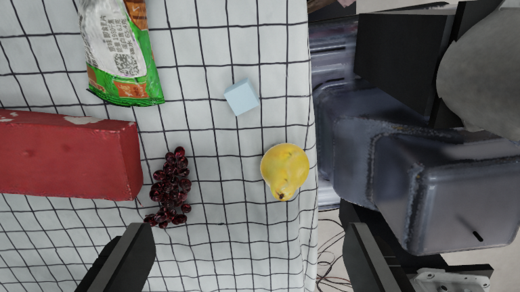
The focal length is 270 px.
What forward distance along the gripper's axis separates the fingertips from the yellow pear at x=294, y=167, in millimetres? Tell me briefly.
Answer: Still 226 mm.
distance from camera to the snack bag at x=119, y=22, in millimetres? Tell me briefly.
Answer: Approximately 296 mm.
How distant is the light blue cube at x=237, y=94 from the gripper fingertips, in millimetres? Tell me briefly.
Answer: Roughly 251 mm.
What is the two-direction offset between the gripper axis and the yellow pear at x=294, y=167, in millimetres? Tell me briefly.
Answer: You'd move 53 mm to the right and 100 mm down.
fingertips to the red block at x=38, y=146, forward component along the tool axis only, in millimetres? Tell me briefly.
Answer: 235 mm from the fingertips.
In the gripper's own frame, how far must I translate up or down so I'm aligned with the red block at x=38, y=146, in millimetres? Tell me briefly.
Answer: It's 72 mm down.
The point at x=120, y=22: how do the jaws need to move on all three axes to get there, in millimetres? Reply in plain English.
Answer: 151 mm to the left, 84 mm up and 232 mm forward to reach the point at x=120, y=22.
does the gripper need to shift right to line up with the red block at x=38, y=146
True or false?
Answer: false
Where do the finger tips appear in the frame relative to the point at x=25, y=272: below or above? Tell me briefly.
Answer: In the frame, the finger tips are above the point at x=25, y=272.
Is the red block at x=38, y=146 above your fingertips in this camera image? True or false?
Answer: True.
